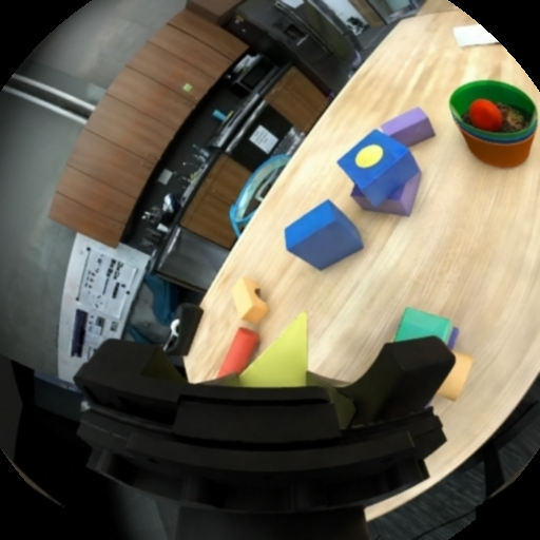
the light orange arch block at <245, 306> range from camera - 364 mm
lateral correction for the light orange arch block at <245, 306> - Left: 41 mm
the blue block at <390, 176> left or right of hand - Right
forward gap from the gripper tips along the gripper's axis to the blue block at <390, 176> - 126 mm
